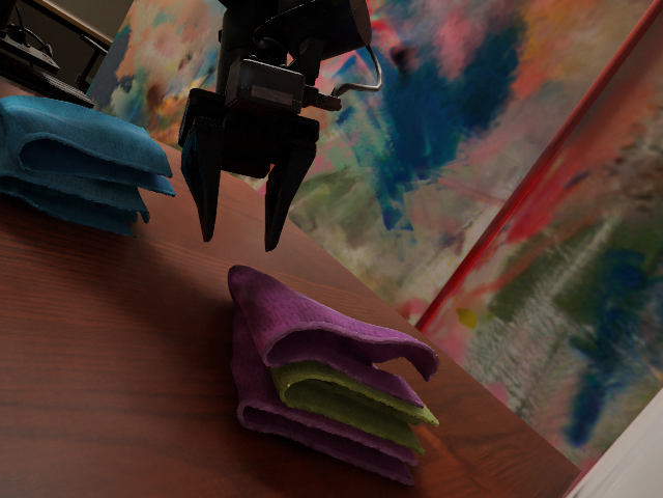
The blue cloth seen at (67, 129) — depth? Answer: 32.6 centimeters
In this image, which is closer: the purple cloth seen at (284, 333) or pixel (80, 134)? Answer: the purple cloth seen at (284, 333)
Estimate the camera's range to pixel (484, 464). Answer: 41.1 centimeters
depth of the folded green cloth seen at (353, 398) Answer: 30.0 centimeters
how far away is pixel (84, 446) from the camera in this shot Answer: 18.0 centimeters
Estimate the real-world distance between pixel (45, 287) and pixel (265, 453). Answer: 15.3 centimeters
